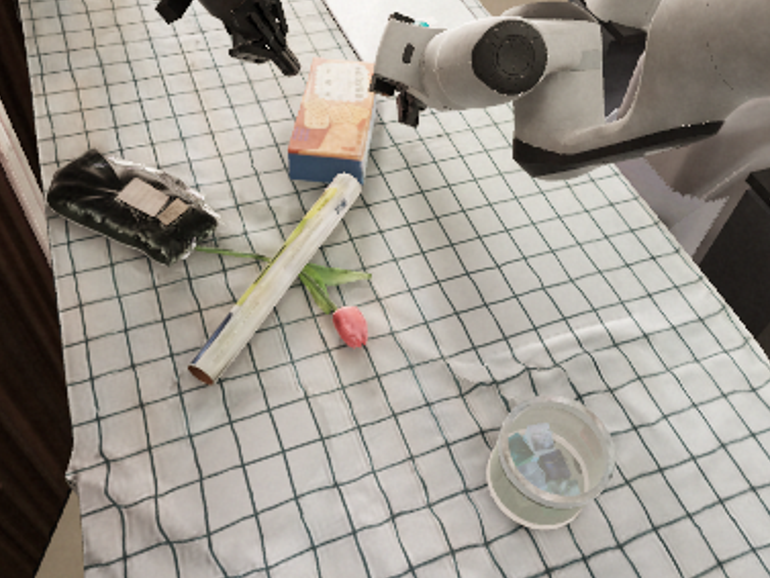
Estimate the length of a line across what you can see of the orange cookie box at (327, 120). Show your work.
True size ≈ 9.8 cm
Edge pixels: (298, 115), (373, 128)
Size in the image = √((373 - 298)² + (128 - 115)²) = 76 px
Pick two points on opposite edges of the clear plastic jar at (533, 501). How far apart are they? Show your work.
True size ≈ 8.4 cm
Edge pixels: (487, 467), (565, 524)
Size in the image = √((565 - 487)² + (524 - 467)²) = 97 px
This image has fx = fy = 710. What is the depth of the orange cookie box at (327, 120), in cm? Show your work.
Distance = focal length · true size / size in the image = 710 · 9.8 / 76 = 91.6 cm
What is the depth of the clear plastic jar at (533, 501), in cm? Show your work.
Distance = focal length · true size / size in the image = 710 · 8.4 / 97 = 61.5 cm
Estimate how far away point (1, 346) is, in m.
1.03
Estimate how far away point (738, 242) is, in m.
1.01
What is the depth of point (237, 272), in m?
0.82
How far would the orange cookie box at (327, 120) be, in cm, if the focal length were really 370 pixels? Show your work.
Distance = focal length · true size / size in the image = 370 · 9.8 / 76 = 47.7 cm
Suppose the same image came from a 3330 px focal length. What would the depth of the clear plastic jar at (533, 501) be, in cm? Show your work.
Distance = focal length · true size / size in the image = 3330 · 8.4 / 97 = 288.4 cm
